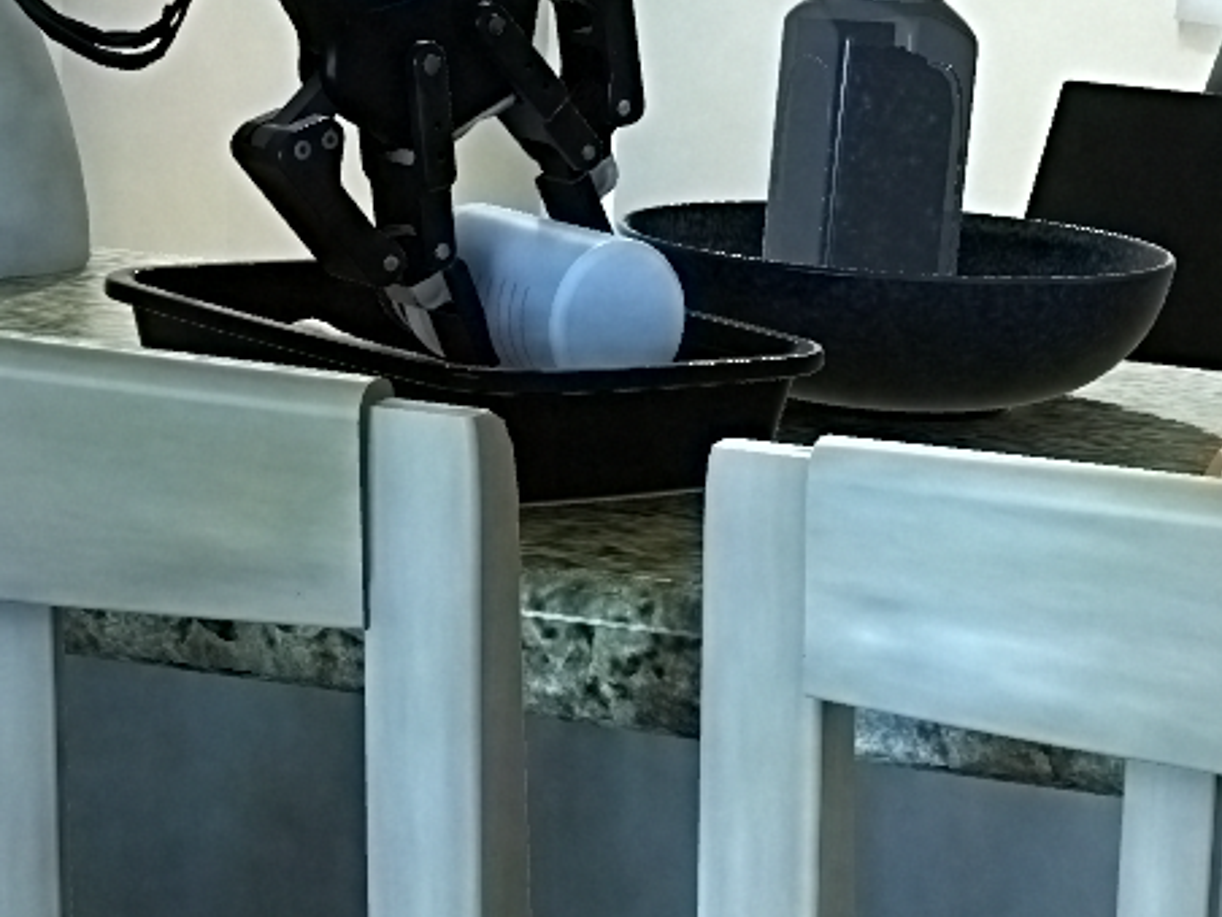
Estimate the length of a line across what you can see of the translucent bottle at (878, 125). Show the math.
Physical span ≈ 6.8 cm
Edge pixels: (776, 115), (969, 134)
Span in pixels = √((969 − 776)² + (134 − 115)²) = 194 px
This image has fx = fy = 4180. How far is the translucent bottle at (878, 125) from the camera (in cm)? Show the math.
Distance from the camera = focal length × physical span / span in pixels = 4180 × 6.8 / 194 = 146.5 cm
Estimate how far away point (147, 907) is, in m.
1.65
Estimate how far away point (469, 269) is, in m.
1.28
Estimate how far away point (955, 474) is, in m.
0.93
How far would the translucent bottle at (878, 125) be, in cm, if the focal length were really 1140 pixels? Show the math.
Distance from the camera = focal length × physical span / span in pixels = 1140 × 6.8 / 194 = 40.0 cm
